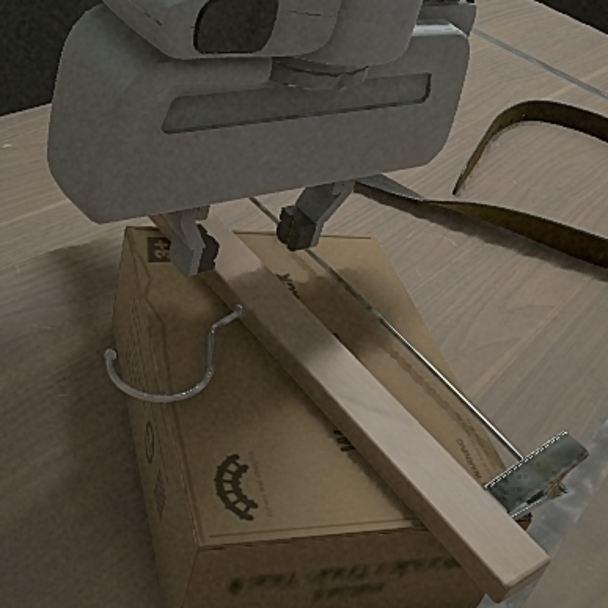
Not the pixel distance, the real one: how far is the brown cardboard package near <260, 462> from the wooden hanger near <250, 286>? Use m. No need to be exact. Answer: 0.10
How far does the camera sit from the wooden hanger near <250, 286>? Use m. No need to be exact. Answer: 0.44
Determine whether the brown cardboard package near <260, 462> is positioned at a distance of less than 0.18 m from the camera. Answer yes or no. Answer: No
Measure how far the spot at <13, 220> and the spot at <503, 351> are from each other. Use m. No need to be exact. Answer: 0.32
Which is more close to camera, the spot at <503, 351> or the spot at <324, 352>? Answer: spot at <324, 352>
